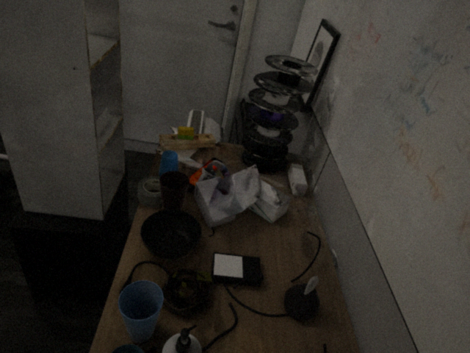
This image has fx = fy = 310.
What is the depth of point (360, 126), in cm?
94.5
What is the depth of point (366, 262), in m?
0.811
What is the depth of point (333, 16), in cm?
131.4
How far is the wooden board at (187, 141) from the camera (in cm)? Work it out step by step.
Real size ≈ 23.2 cm
Opposite edges: (159, 142), (215, 141)
Size in pixels = √((215 - 159)² + (142 - 141)²) = 56 px
Distance from the camera = focal length · real size / size in pixels = 310 · 23.2 / 56 = 128.4 cm
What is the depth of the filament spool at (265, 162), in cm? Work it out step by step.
Real size ≈ 19.6 cm
Opposite edges: (241, 158), (286, 167)
Size in pixels = √((286 - 241)² + (167 - 158)²) = 46 px
Distance from the camera = focal length · real size / size in pixels = 310 · 19.6 / 46 = 132.1 cm
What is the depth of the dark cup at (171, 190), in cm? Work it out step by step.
Real size ≈ 7.7 cm
Opposite edges: (161, 190), (187, 190)
Size in pixels = 187 - 161 = 26 px
Distance from the camera = focal length · real size / size in pixels = 310 · 7.7 / 26 = 91.8 cm
